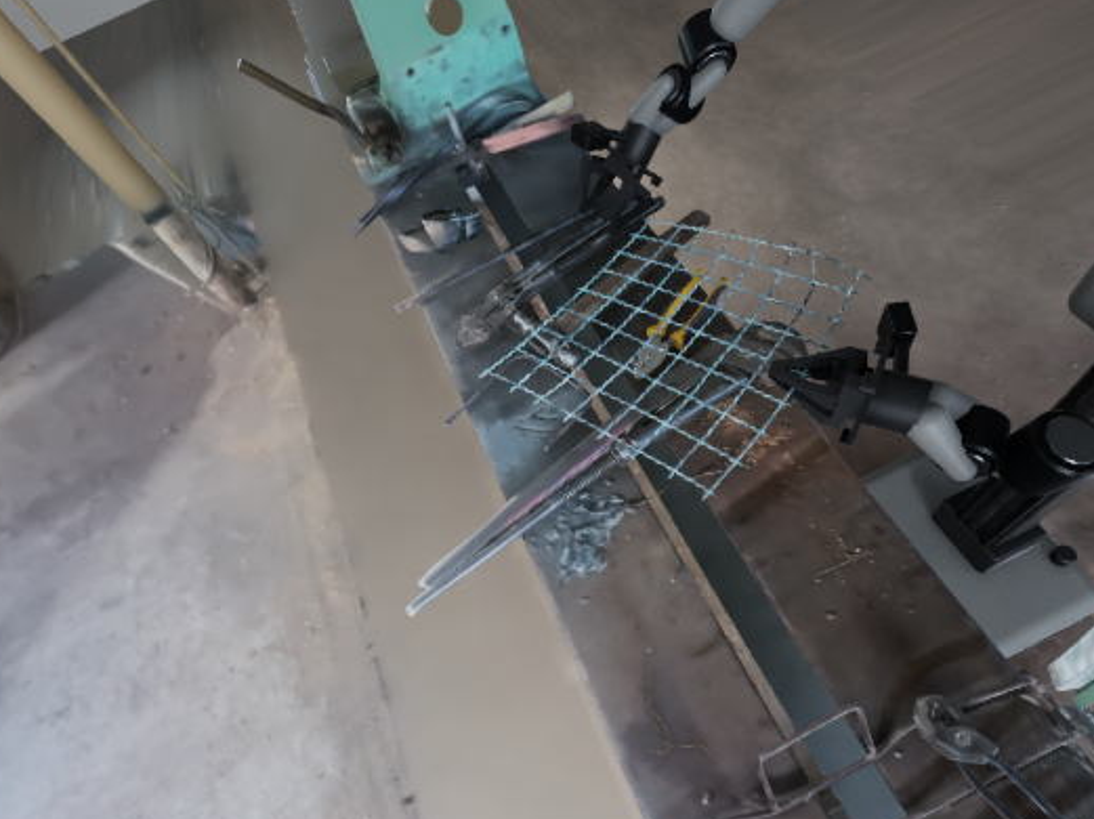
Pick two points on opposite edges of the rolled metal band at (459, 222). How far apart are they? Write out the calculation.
True span ≈ 8.9 cm
Edge pixels: (428, 233), (480, 216)
Span in the image = sqrt((480 - 428)^2 + (233 - 216)^2) = 55 px
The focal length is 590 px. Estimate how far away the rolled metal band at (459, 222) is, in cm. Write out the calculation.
Depth = focal length * true span / span in the image = 590 * 8.9 / 55 = 95.5 cm
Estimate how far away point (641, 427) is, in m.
0.730
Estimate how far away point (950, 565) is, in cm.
127.8
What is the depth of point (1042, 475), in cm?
51.7
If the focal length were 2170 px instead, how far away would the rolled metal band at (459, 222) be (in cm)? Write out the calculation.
Depth = focal length * true span / span in the image = 2170 * 8.9 / 55 = 351.1 cm
